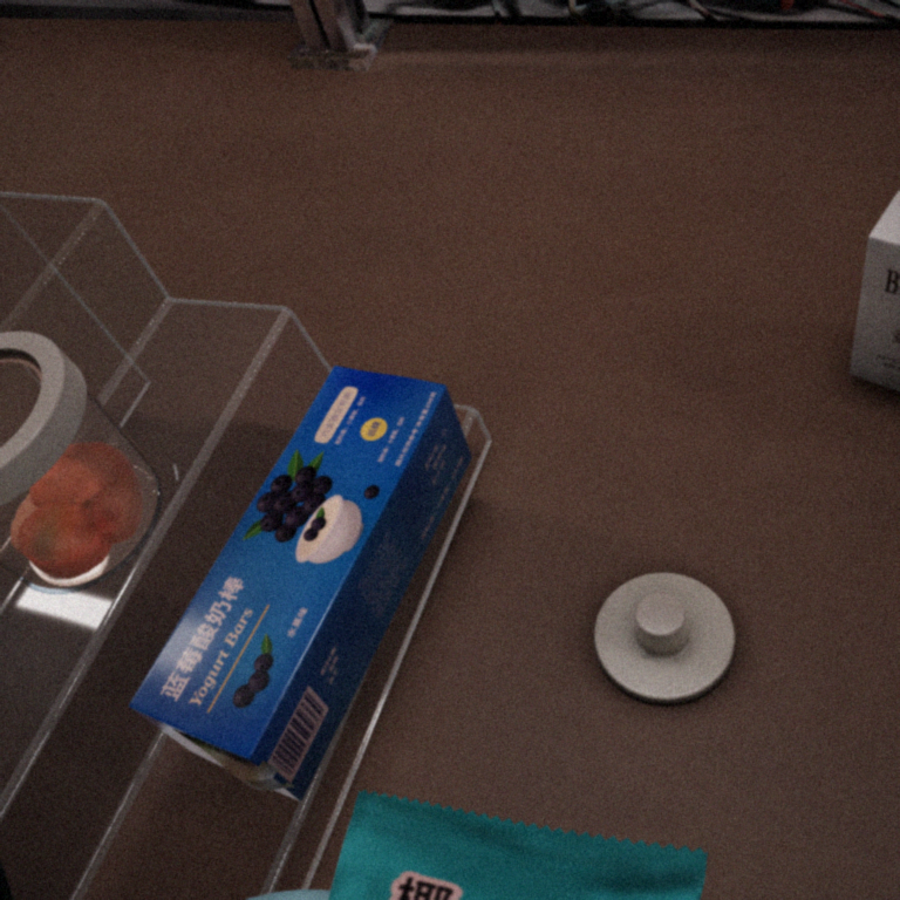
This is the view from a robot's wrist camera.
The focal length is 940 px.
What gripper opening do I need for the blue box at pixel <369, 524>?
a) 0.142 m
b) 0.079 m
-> b
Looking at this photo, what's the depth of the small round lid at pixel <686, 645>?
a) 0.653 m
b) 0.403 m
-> b
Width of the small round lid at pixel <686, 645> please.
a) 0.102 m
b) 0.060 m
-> b
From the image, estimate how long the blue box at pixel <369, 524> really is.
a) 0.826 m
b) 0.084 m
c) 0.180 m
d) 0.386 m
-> c
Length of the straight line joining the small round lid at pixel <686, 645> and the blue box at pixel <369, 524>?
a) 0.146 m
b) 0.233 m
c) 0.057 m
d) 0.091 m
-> a
